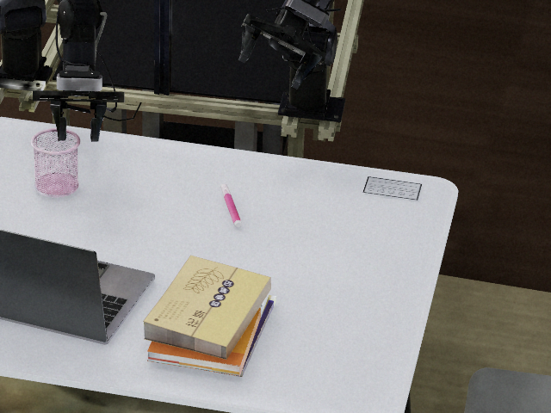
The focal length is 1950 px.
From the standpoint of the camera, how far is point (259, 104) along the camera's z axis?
3.89m

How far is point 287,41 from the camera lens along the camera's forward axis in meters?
3.57

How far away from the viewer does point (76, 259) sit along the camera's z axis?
3.00 meters

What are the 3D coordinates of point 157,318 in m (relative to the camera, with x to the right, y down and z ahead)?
(-0.185, 0.177, 3.068)

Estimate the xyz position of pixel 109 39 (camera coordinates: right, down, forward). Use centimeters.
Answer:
(-34.8, -35.1, 408.6)

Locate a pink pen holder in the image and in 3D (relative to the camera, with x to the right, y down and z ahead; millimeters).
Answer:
[43, 182], at (-419, -43, 3518)

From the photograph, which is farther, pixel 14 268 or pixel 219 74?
pixel 219 74

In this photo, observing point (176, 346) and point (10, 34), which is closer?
point (176, 346)

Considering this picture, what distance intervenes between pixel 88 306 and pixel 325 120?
87.7 centimetres

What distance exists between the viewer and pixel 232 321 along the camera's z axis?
3.08 metres

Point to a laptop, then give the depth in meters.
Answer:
(77, 285), 3.037 meters

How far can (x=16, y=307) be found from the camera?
3.13m

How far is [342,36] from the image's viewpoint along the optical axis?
4086 millimetres

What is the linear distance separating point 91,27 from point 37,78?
1.482 feet

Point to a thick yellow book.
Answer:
[205, 286]

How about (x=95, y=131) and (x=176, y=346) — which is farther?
(x=95, y=131)

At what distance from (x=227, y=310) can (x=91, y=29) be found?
63.2 cm

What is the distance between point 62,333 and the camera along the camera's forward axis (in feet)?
10.27

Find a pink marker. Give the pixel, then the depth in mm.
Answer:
(232,212), 3438 mm

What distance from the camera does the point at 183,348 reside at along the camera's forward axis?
10.028 feet

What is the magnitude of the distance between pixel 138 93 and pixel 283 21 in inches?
19.09
